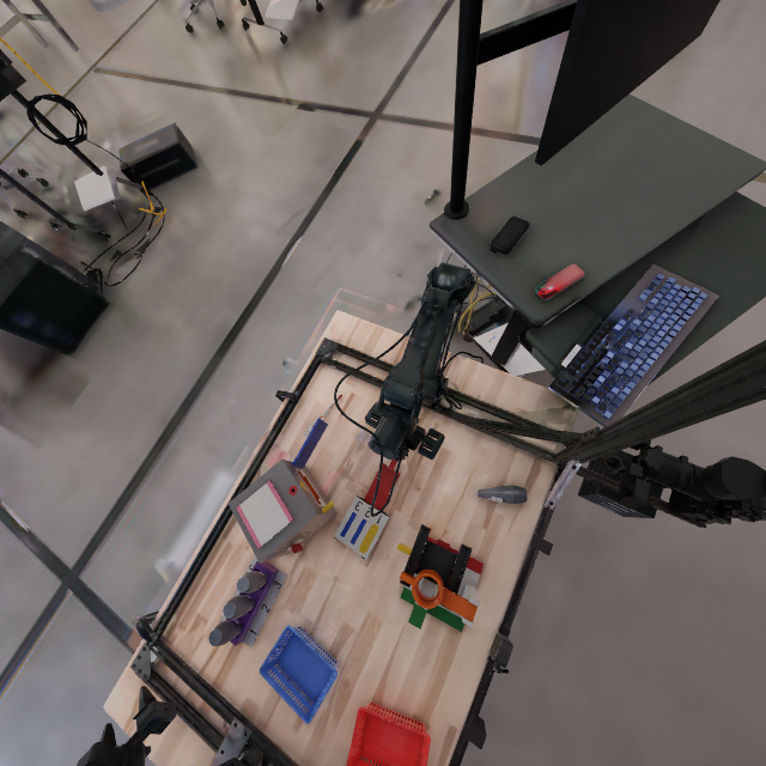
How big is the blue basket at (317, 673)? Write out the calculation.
Actual span ≈ 15.1 cm
Edges: (274, 646), (325, 695)
Apparent span = √((325 − 274)² + (695 − 646)²) = 71 px
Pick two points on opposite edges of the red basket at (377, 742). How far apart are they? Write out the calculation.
Actual span ≈ 15.2 cm
Edges: (353, 733), (427, 733)
Apparent span = 427 − 353 = 74 px
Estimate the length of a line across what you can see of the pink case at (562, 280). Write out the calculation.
Actual span ≈ 11.9 cm
Edges: (538, 295), (580, 269)
Apparent span = √((580 − 538)² + (295 − 269)²) = 49 px
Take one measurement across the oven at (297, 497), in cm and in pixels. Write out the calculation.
Actual span ≈ 19.6 cm
Edges: (270, 469), (323, 524)
Apparent span = √((323 − 270)² + (524 − 469)²) = 76 px
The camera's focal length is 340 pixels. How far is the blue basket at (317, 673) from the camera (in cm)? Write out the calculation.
Distance from the camera = focal length × actual span / apparent span = 340 × 15.1 / 71 = 72.3 cm
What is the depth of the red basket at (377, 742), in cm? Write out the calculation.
Distance from the camera = focal length × actual span / apparent span = 340 × 15.2 / 74 = 69.8 cm
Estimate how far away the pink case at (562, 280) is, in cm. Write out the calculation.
Distance from the camera = focal length × actual span / apparent span = 340 × 11.9 / 49 = 82.6 cm
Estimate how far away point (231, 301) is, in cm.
234.6
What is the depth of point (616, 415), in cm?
79.2
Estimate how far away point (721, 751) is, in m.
1.201
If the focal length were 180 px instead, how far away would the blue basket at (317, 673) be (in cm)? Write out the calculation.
Distance from the camera = focal length × actual span / apparent span = 180 × 15.1 / 71 = 38.3 cm
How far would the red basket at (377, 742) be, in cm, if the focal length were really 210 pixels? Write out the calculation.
Distance from the camera = focal length × actual span / apparent span = 210 × 15.2 / 74 = 43.1 cm
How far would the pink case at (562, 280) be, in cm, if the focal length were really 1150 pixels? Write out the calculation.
Distance from the camera = focal length × actual span / apparent span = 1150 × 11.9 / 49 = 279.3 cm
